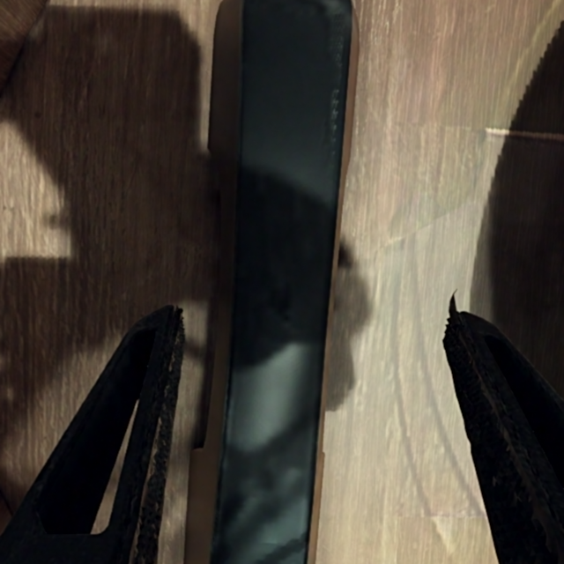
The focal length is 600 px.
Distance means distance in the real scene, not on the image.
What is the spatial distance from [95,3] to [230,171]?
0.072 metres

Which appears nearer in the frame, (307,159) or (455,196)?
(307,159)

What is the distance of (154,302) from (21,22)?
0.093 metres

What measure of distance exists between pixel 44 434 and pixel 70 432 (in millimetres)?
125

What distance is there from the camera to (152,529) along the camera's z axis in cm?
8.6

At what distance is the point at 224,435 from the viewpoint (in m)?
0.168

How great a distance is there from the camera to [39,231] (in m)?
0.191

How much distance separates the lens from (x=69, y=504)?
8.6 centimetres

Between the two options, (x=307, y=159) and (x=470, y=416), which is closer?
(x=470, y=416)

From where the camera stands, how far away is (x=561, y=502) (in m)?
0.078

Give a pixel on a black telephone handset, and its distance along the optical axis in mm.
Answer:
[277,292], 163 mm

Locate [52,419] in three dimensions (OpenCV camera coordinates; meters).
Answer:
(-0.077, 0.046, 0.199)

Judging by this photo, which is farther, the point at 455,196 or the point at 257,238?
the point at 455,196

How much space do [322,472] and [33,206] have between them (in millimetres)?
131

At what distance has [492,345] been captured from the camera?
0.370 ft

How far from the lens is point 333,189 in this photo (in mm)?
164

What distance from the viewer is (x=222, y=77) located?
178mm

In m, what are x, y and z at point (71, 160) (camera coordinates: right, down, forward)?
(-0.067, -0.038, 0.189)
